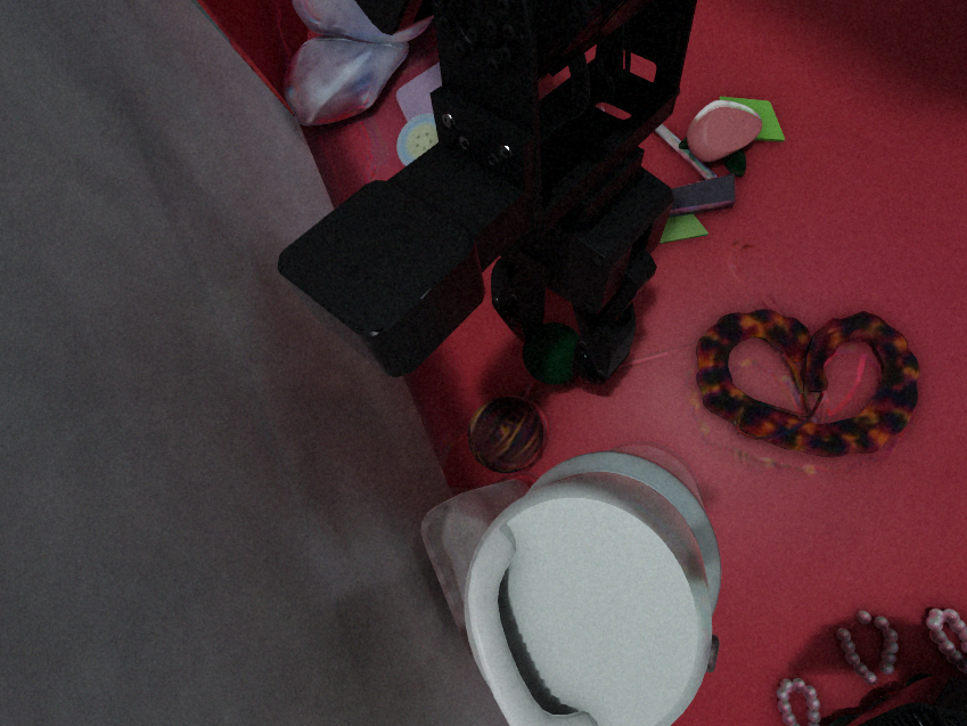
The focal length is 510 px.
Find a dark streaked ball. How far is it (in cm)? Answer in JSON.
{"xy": [504, 429], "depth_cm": 36.9}
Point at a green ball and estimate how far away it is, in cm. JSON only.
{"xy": [547, 349], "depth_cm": 34.9}
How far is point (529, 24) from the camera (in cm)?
12.6
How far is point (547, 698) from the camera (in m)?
0.137
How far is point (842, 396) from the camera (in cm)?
36.7
